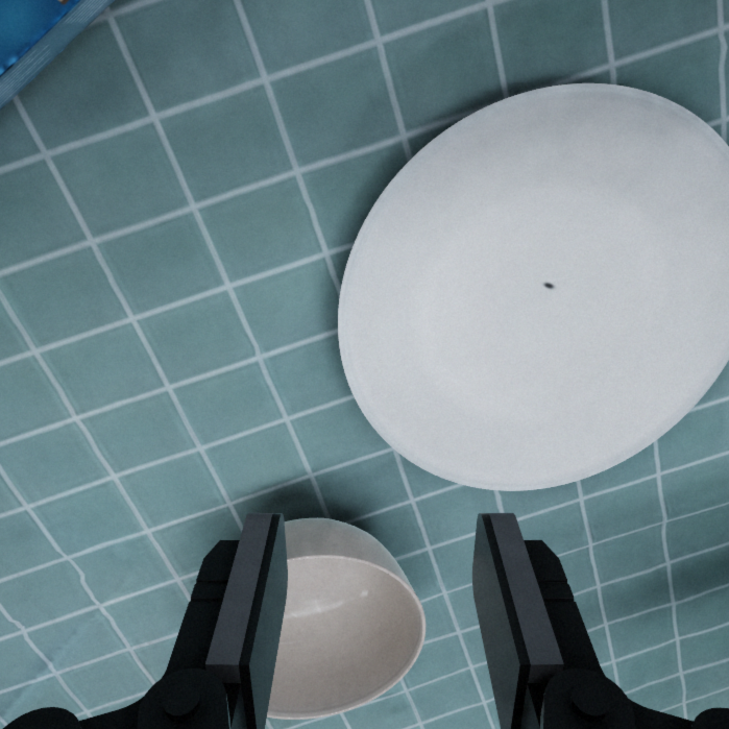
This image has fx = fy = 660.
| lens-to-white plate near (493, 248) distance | 30.5 centimetres |
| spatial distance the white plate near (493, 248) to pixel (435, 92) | 7.4 centimetres |
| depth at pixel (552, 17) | 26.8 centimetres |
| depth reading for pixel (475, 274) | 31.0 centimetres |
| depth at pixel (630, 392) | 34.9 centimetres |
